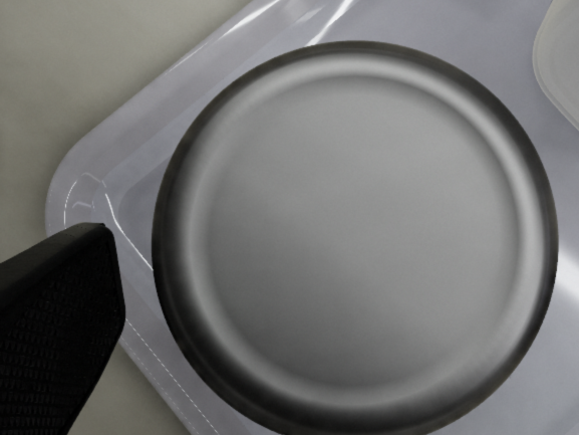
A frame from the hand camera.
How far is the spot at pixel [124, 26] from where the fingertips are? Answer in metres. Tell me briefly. roughly 0.163m
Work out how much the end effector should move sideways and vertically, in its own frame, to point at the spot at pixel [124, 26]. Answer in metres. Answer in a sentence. Shift 0.093m to the left and 0.013m up.
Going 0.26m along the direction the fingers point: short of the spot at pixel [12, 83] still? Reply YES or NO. NO
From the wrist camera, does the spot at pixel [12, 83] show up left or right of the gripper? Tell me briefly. Left for the spot at pixel [12, 83].
